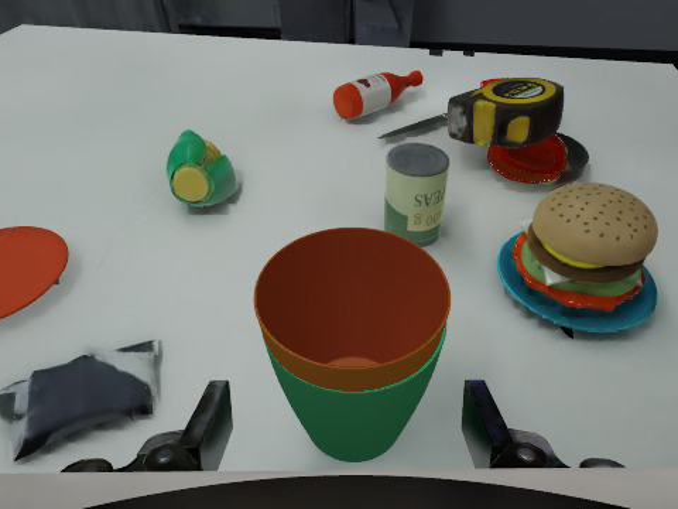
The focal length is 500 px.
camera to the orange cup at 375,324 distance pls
About 0.255 m
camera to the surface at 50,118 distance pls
About 0.521 m
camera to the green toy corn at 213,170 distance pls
About 0.386 m
